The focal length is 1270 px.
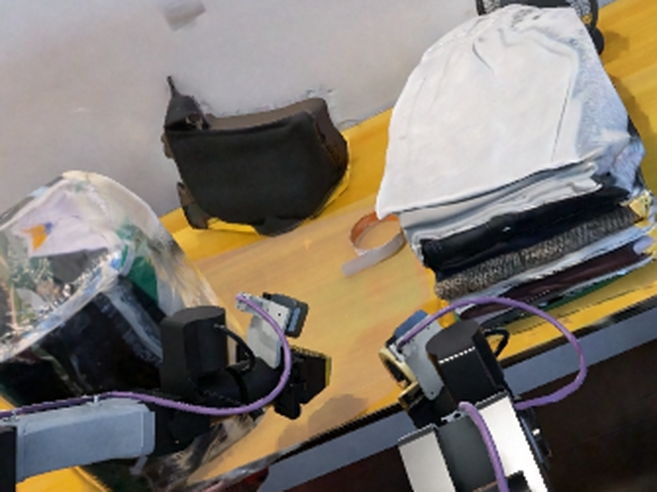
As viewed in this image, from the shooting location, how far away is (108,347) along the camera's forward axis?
4.664 ft

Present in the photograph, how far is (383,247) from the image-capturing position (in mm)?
1676

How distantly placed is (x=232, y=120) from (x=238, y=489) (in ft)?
1.79

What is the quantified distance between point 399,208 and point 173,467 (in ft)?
1.40

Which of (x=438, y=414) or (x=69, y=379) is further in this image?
(x=69, y=379)

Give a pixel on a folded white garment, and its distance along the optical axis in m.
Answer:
[483, 91], 1.504 m

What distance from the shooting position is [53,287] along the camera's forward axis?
1390 mm

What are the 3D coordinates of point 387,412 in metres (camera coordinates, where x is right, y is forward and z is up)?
(0.070, 1.513, -0.199)

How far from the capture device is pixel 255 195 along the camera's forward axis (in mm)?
1815

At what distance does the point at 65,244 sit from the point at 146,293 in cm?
10.5

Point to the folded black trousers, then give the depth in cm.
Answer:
(475,236), 140.5 cm

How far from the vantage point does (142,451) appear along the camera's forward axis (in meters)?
1.27

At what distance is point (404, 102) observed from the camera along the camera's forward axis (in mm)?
1554

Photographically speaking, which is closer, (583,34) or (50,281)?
(50,281)

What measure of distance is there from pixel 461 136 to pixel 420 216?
120mm

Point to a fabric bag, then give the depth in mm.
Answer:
(255, 171), 1800 mm

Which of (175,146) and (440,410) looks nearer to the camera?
(440,410)

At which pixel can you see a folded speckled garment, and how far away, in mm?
(457, 287), 1447 mm

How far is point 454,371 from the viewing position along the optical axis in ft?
3.85

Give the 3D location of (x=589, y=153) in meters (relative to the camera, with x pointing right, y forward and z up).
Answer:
(0.274, 1.347, 0.097)

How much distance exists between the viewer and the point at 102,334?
4.627 ft
